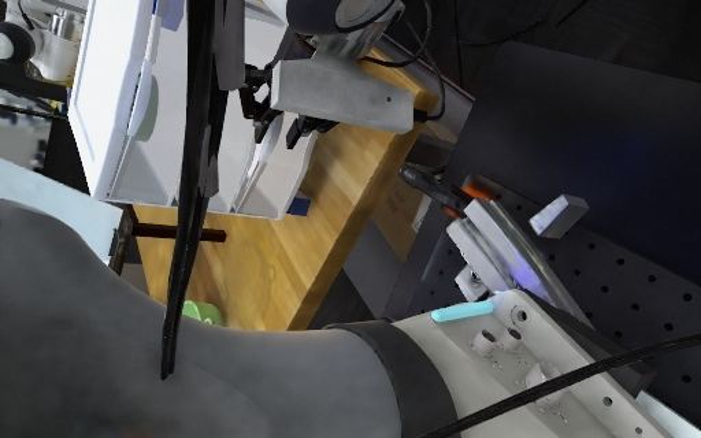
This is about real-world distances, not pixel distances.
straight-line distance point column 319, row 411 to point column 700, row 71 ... 111.1 centimeters
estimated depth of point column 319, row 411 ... 23.8 centimeters
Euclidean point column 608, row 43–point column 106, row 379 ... 126.5 centimeters
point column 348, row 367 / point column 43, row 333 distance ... 14.8 centimeters
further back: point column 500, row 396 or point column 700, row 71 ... point column 700, row 71
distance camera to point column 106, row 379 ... 19.5 centimeters
